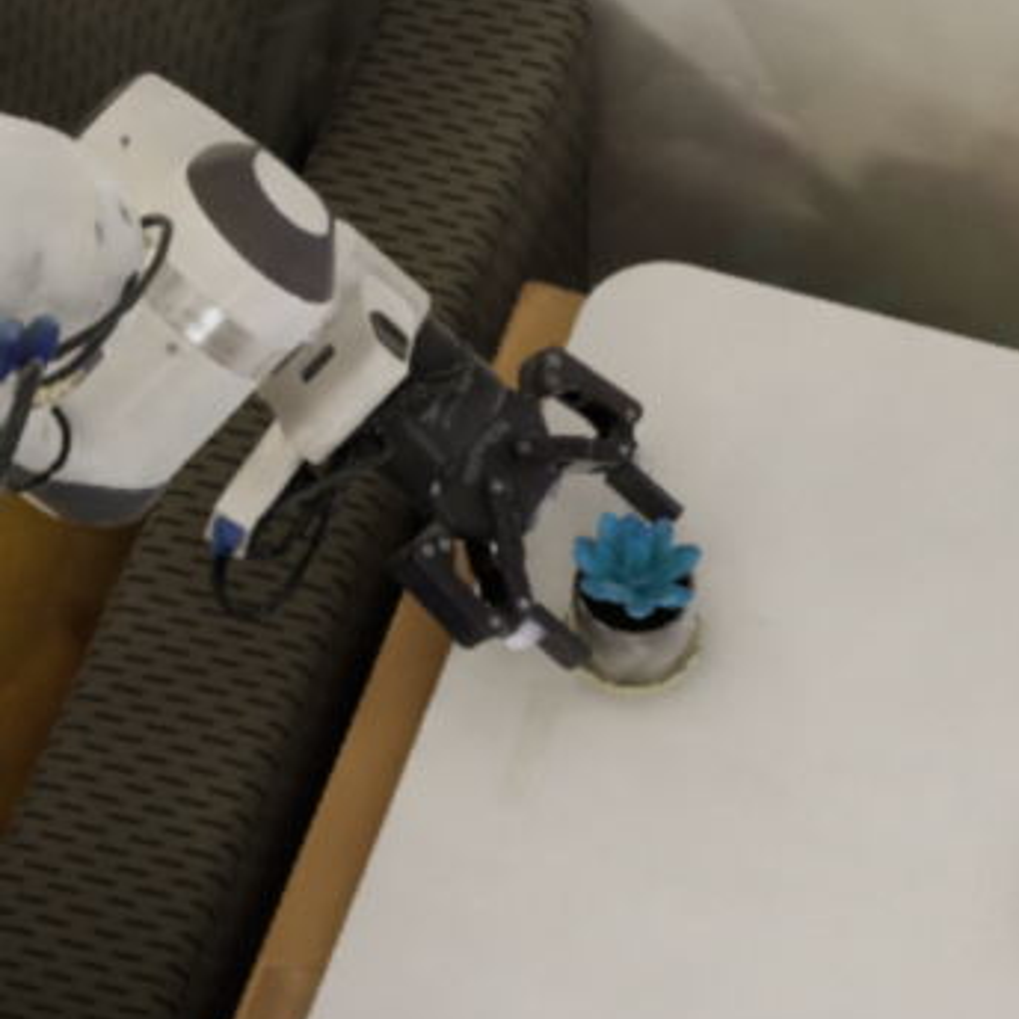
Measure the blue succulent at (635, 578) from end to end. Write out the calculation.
True span ≈ 8.0 cm
Edges: (629, 678), (639, 518)
Span in pixels = √((639 − 629)² + (678 − 518)²) = 160 px
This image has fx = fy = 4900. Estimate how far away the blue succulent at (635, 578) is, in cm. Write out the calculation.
Distance from the camera = focal length × true span / span in pixels = 4900 × 8.0 / 160 = 245.0 cm
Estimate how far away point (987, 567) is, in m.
2.445
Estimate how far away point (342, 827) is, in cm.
238.6
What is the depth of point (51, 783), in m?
2.400
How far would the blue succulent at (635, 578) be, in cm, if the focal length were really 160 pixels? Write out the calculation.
Distance from the camera = focal length × true span / span in pixels = 160 × 8.0 / 160 = 8.0 cm
